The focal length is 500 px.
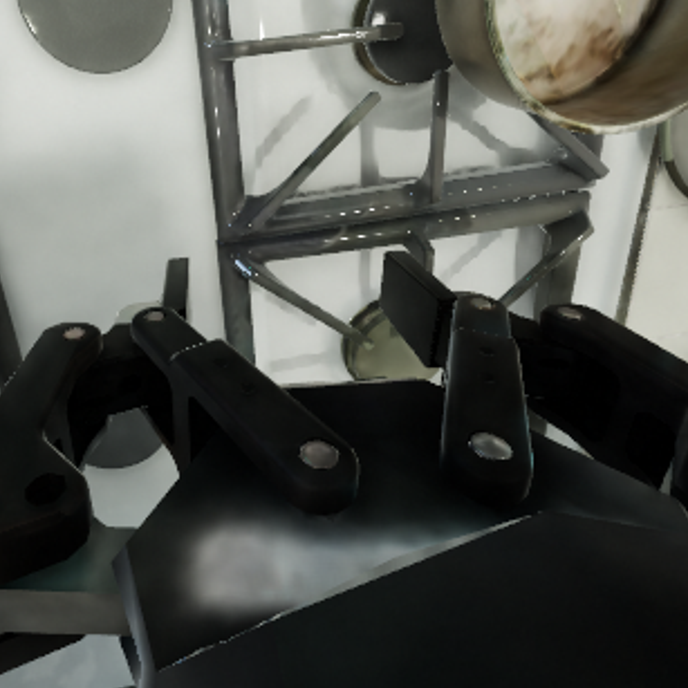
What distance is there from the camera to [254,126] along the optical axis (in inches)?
11.73

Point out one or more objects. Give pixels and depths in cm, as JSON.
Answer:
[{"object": "burner cap", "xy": [90, 1], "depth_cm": 19.9}]

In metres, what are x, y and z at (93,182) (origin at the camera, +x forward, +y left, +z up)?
(0.254, 0.151, 0.097)

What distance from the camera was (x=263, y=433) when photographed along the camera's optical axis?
8.0cm

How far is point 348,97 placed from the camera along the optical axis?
31.7cm

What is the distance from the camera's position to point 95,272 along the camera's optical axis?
28.4 cm

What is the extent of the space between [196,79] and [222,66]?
1.9 centimetres

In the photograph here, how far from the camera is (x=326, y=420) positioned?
9.5cm

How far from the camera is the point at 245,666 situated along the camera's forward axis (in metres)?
0.046

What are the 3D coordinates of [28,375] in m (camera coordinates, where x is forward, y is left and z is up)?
(0.088, 0.063, -0.006)

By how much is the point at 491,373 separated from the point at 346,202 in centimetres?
24.0

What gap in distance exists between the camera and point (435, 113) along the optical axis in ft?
0.944

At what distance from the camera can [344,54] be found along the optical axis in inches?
11.62

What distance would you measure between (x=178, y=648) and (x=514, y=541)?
38 millimetres
